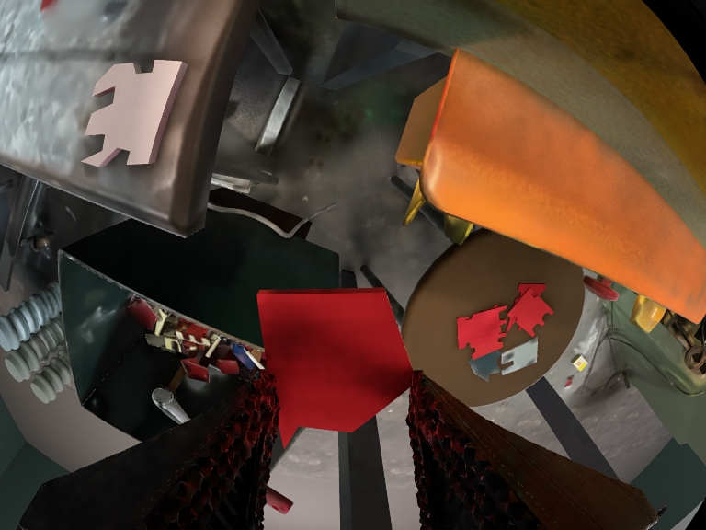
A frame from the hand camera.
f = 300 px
* **distance the small pale pink component at x=129, y=127 to the light grey component at x=521, y=357:** 0.52 m.
* **distance the red component at x=331, y=357 to the spot at x=543, y=245:** 0.12 m.
* **distance the spot at x=229, y=266 to the spot at x=357, y=414:** 0.29 m.
* **distance the spot at x=516, y=108 to the spot at x=544, y=366:** 0.48 m.
* **distance the spot at x=452, y=257 to the spot at x=387, y=402:** 0.29 m.
* **the spot at x=229, y=266 distance to camera:** 0.34 m.
* **the red component at x=331, y=357 or the light grey component at x=521, y=357 nearer camera:** The red component.
